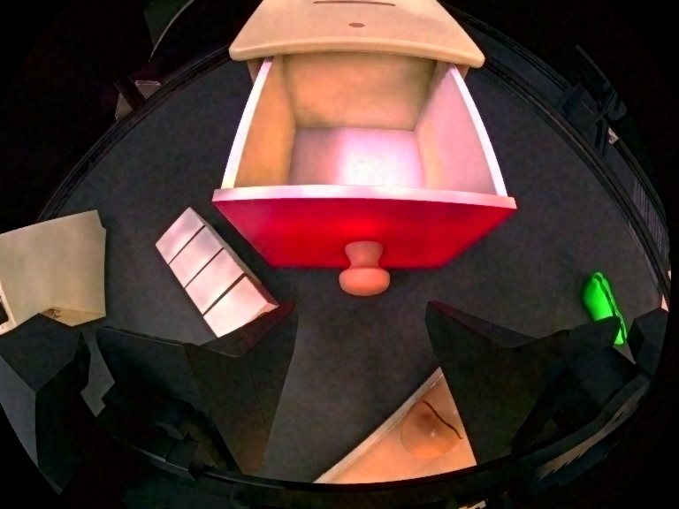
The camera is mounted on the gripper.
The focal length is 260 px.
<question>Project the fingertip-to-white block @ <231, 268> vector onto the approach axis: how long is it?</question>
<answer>About 3.6 cm along the axis.</answer>
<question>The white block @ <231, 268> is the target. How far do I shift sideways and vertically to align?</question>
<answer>7.5 cm left and 0.8 cm up to line up with the white block @ <231, 268>.</answer>
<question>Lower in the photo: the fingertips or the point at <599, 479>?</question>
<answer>In the photo, the point at <599, 479> appears lower than the fingertips.</answer>
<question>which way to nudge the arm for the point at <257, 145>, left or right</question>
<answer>Left.</answer>
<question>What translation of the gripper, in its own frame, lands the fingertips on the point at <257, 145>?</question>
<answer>In the gripper frame, the offset from the fingertips to the point at <257, 145> is 4.9 cm left, 7.5 cm up and 2.1 cm forward.</answer>
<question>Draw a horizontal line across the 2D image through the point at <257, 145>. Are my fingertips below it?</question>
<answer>Yes.</answer>
